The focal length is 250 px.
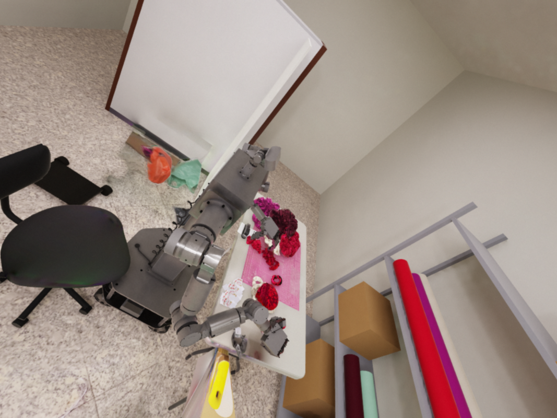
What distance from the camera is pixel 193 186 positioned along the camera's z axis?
101.15 inches

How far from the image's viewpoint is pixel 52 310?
1.41 meters

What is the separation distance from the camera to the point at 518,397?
1119 mm

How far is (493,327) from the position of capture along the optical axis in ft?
4.44

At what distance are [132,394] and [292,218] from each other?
1449 mm

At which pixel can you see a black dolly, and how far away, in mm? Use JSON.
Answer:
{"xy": [68, 179], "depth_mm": 1847}

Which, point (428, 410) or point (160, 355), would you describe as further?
point (160, 355)

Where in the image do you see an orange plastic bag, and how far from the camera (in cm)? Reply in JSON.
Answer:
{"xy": [156, 155], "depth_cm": 245.1}

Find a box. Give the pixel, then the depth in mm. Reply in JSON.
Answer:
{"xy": [206, 360], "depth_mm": 1175}

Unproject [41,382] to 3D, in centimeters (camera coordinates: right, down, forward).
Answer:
(-117.2, 85.8, 123.2)

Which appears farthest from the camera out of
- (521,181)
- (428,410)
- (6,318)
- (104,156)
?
(104,156)

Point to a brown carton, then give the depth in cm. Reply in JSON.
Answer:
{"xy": [138, 140], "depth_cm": 253.9}

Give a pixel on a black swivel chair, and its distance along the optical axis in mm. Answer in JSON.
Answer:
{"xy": [101, 259], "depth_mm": 1255}

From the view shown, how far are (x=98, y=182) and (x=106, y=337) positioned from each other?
122.2 cm

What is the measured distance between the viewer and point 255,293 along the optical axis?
4.622 ft

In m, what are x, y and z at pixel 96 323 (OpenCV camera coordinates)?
(-1.100, 0.688, 1.502)

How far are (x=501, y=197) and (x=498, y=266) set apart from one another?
1.977 ft

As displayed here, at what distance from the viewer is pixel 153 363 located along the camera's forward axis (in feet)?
5.11

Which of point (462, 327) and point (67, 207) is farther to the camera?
point (462, 327)

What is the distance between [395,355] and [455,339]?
404mm

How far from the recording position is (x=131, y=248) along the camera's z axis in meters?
1.47

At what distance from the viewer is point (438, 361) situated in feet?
3.83

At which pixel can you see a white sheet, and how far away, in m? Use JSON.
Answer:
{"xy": [225, 411], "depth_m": 1.019}
